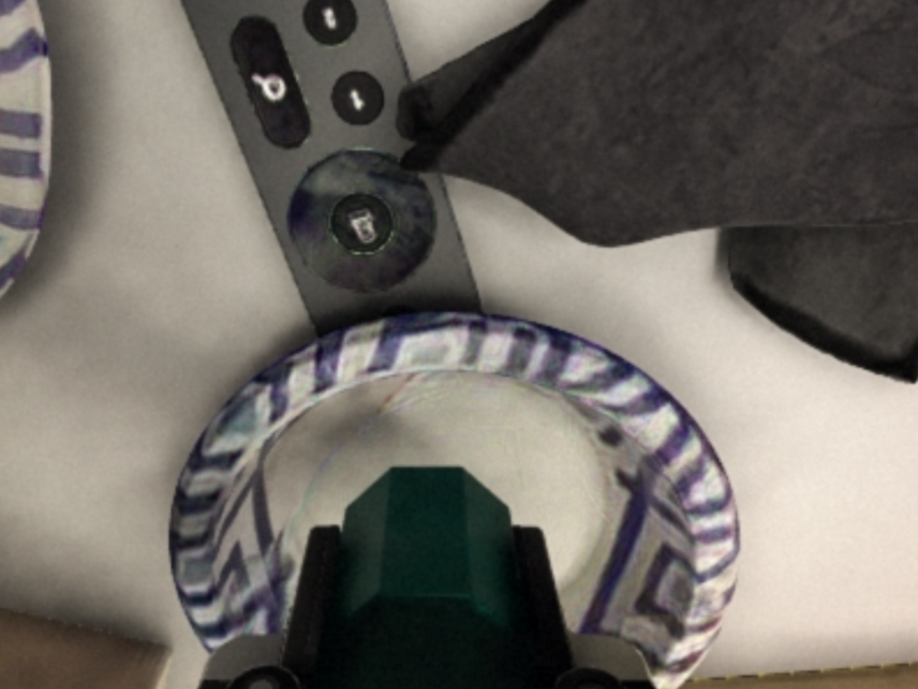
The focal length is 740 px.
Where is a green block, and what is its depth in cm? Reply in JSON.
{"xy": [459, 678], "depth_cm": 13.3}
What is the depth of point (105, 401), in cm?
22.3
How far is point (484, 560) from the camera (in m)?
0.138
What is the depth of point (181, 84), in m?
0.188
